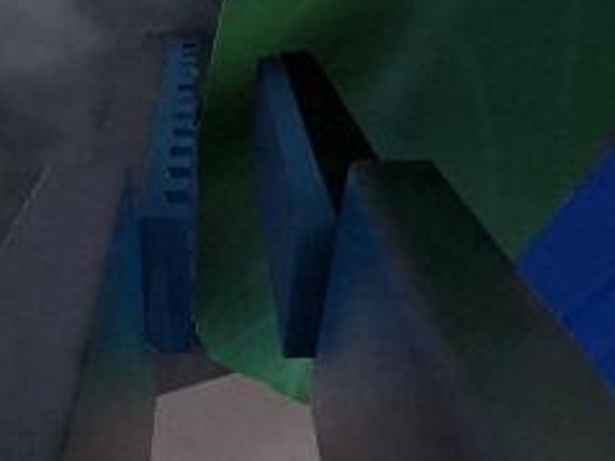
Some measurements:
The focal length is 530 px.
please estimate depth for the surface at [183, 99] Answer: 59 millimeters.
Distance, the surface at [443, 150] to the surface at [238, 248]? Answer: 40 millimeters.
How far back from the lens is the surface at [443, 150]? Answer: 90 millimeters.
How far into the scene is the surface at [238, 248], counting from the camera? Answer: 101 millimeters.
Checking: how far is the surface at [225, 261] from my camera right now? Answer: 103 millimeters.
